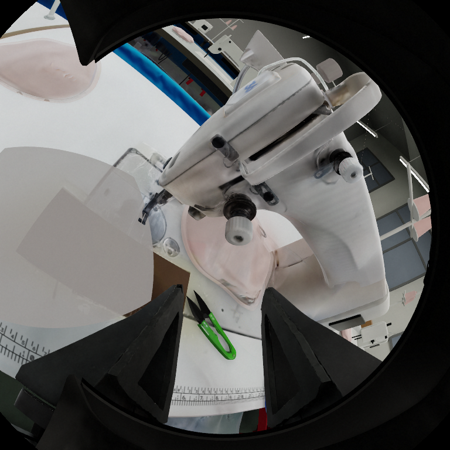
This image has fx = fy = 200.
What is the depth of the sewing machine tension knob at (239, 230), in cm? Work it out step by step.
Actual size ≈ 2.0 cm
Edges: (239, 216), (239, 245)
Size in the image = 245 - 216 = 29 px
Depth = focal length * actual size / size in the image = 200 * 2.0 / 29 = 13.8 cm
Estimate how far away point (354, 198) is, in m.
0.140
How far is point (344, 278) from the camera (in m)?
0.243
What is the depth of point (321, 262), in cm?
22.1
